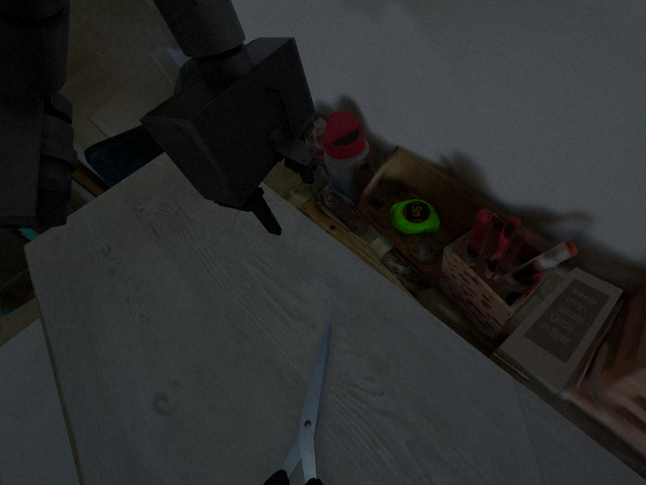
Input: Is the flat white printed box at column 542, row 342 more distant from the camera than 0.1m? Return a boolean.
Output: true
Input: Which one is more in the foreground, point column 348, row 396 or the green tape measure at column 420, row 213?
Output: Point column 348, row 396 is nearer the lens.
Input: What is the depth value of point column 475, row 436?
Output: About 0.226m.
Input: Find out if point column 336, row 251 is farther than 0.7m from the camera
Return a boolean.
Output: false
